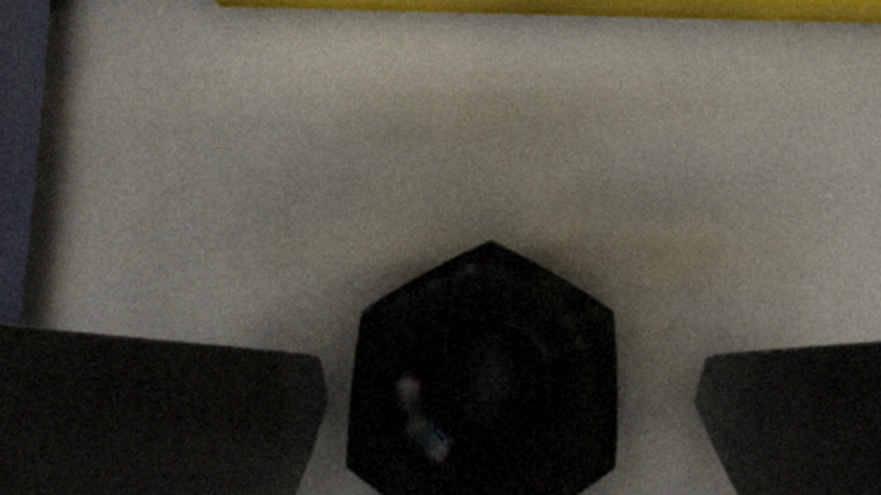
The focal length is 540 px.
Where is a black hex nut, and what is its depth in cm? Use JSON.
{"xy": [485, 293], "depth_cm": 9.4}
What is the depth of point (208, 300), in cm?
11.5
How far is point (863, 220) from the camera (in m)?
0.120
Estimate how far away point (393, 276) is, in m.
0.116
